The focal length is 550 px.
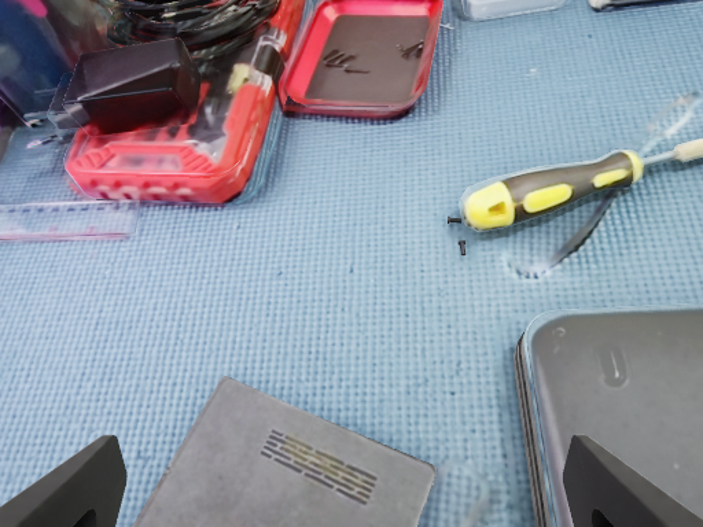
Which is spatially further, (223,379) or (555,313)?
(223,379)

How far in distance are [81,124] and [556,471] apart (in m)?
0.292

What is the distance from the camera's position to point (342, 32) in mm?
364

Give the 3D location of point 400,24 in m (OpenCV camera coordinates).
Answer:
(0.032, -0.156, 0.358)

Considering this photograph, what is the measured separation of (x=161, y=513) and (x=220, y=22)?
258 mm

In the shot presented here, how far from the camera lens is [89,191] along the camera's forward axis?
1.051 ft

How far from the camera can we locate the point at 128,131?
31.4 cm

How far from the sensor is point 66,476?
0.330 feet

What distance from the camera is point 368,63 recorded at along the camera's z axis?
1.131 ft

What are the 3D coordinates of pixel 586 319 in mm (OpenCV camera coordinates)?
(92, 22, 214)

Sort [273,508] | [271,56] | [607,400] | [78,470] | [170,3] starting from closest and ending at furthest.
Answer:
[78,470]
[607,400]
[273,508]
[170,3]
[271,56]

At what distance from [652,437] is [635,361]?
27 millimetres

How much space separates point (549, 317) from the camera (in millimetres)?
217

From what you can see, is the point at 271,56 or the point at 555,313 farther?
the point at 271,56

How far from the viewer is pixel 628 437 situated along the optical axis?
19.0 cm

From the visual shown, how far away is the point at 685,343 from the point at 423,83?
19.1cm

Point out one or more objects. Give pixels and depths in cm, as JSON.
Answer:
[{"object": "clear ruler", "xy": [92, 221], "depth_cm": 31.8}, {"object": "black wall charger", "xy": [120, 92], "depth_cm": 29.2}, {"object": "red tool case", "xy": [133, 169], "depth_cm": 30.2}]

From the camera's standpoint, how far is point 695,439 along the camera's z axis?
18.6 centimetres
